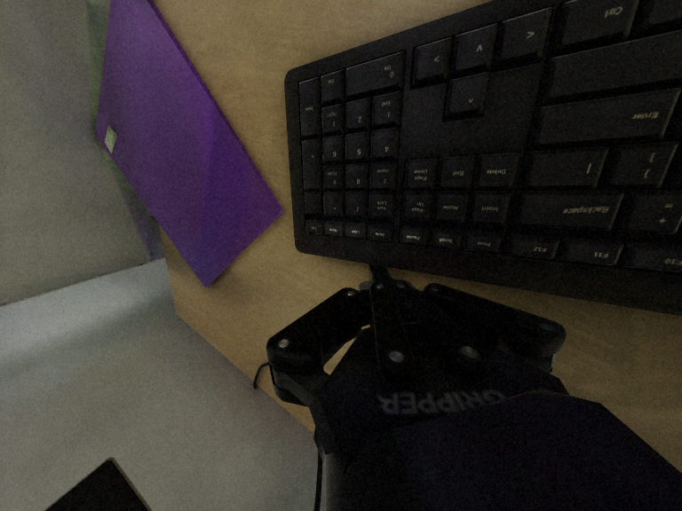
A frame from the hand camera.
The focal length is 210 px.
Tell me the distance from the viewpoint to the surface at (278, 453). I need it in inches. Tell me briefly.
Answer:
13.3 inches or so.
distance camera the purple sheet located at (153, 114)
I need it in inches. Answer in a sentence.
Answer:
I'd say 10.1 inches.
quick q: the surface at (533, 484) under 0.7 inches from the cam?
Answer:
No.
Quick one: depth of the surface at (91, 496)? I need it in inches. Tell me briefly.
Answer:
3.4 inches, roughly.
